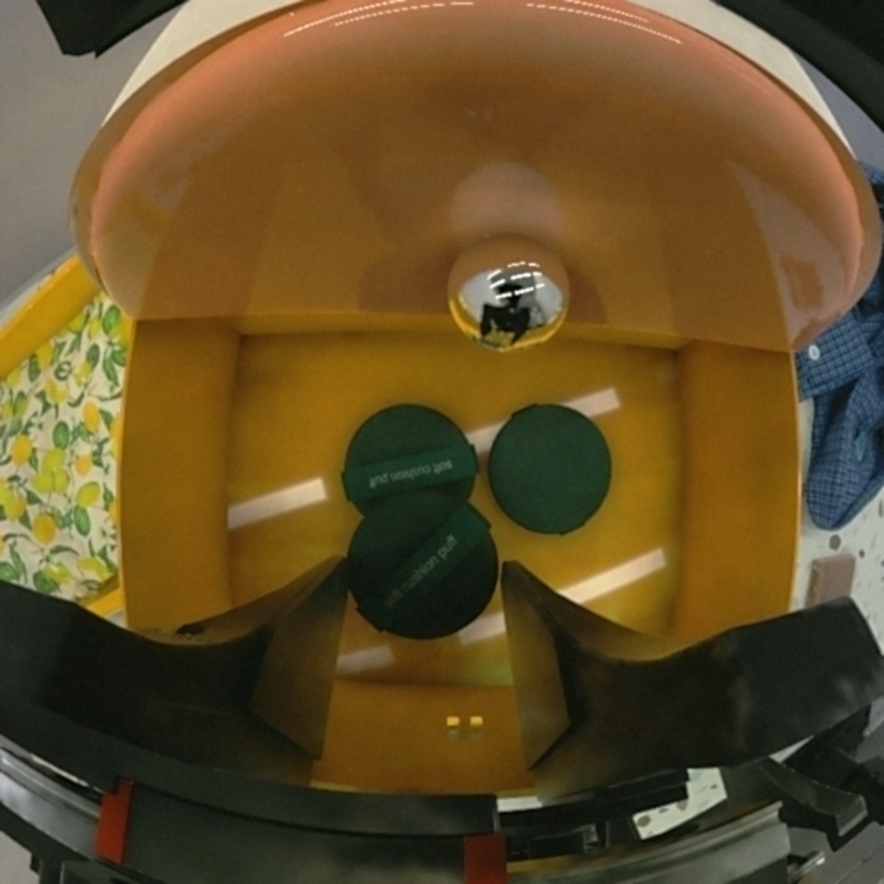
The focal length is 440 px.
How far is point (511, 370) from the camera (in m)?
0.182
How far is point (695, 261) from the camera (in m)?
0.066
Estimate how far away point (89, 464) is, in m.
0.244
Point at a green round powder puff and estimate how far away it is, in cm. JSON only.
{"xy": [434, 539], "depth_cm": 13.8}
